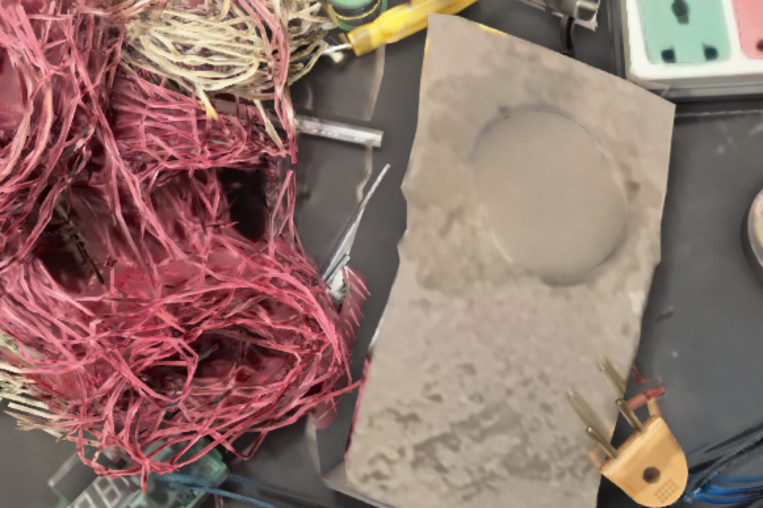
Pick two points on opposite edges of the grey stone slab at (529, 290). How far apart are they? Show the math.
True size ≈ 11.7 cm
Endpoints: (399, 261), (643, 316)
Size in pixels = √((643 − 399)² + (316 − 261)²) = 250 px
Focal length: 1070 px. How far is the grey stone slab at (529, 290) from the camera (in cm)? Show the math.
Depth = focal length × true size / size in pixels = 1070 × 11.7 / 250 = 50.1 cm
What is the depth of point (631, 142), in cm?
52.1
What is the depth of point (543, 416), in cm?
49.6
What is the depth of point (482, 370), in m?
0.505
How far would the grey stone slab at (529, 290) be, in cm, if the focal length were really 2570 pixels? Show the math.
Depth = focal length × true size / size in pixels = 2570 × 11.7 / 250 = 120.3 cm
